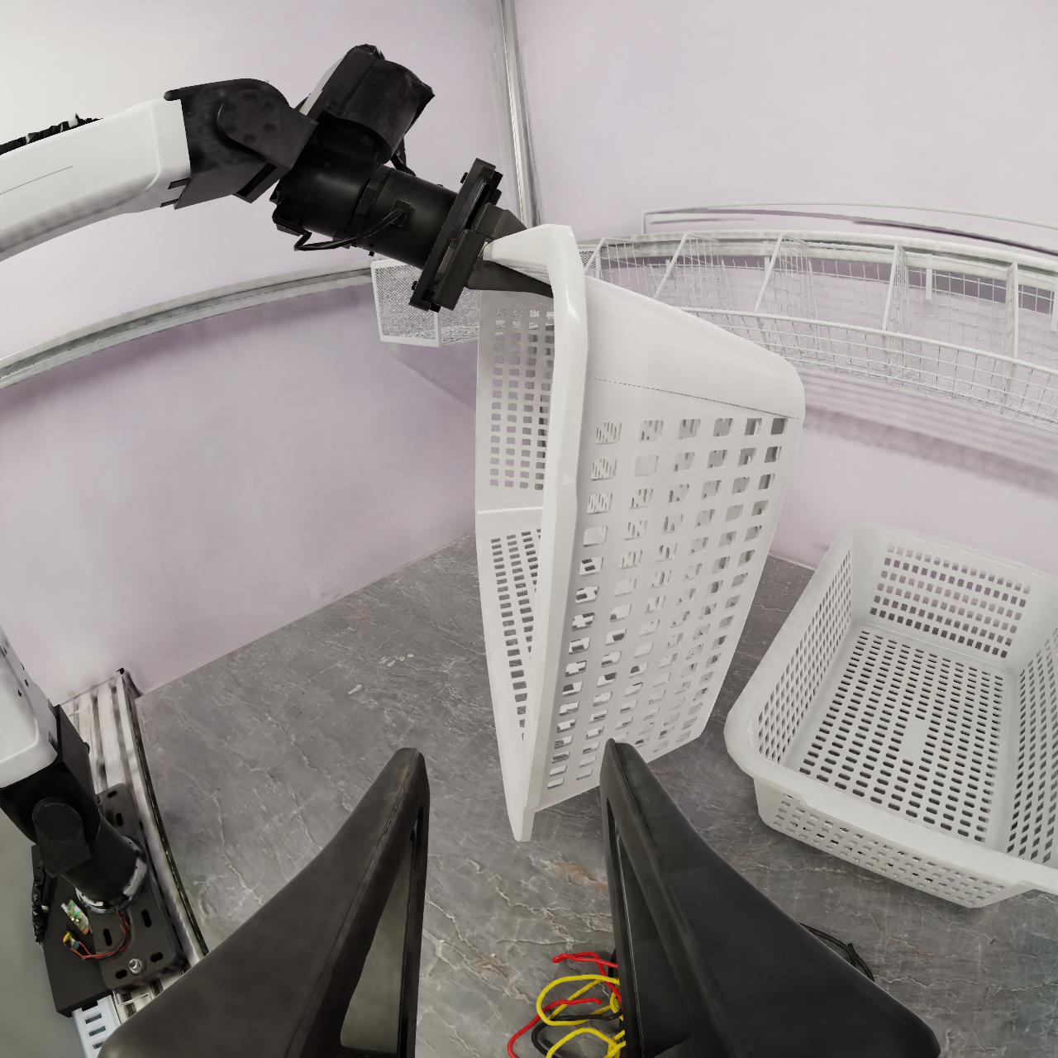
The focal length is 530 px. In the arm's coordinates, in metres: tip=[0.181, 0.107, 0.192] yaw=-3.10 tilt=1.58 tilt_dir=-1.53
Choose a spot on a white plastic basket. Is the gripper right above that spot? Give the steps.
White plastic basket: pixel (592, 444)
Spot straight below the gripper: (564, 1012)
Offset right in the image ≈ 0.027 m
Offset up in the image ≈ 0.068 m
Image right, in the arm's axes = (cos(yaw), sin(yaw)) = (cos(-3.10), sin(-3.10)) = (-0.999, -0.042)
Image up, in the arm's axes = (-sin(yaw), cos(yaw)) = (0.042, -0.999)
Move = offset right × image right + offset up × image up = 0.027 × (-0.999, -0.042) + 0.068 × (0.042, -0.999) = (-0.024, -0.069) m
New position = tip + move = (0.181, 0.107) + (-0.024, -0.069) = (0.157, 0.038) m
Length of the move = √((-0.024)² + (-0.069)²) = 0.073 m
Lined up (within 0.02 m)? 0.073 ≥ 0.02, so no
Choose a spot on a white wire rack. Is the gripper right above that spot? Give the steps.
White wire rack: pixel (1031, 365)
Spot straight below the gripper: (564, 1012)
Offset right in the image ≈ 0.367 m
Offset up in the image ≈ 0.189 m
Image right, in the arm's axes = (cos(yaw), sin(yaw)) = (cos(-3.10), sin(-3.10)) = (-0.999, -0.042)
Image up, in the arm's axes = (-sin(yaw), cos(yaw)) = (0.042, -0.999)
Move = offset right × image right + offset up × image up = 0.367 × (-0.999, -0.042) + 0.189 × (0.042, -0.999) = (-0.359, -0.204) m
New position = tip + move = (0.181, 0.107) + (-0.359, -0.204) = (-0.178, -0.097) m
Length of the move = √((-0.359)² + (-0.204)²) = 0.413 m
Lined up (within 0.02 m)? 0.413 ≥ 0.02, so no
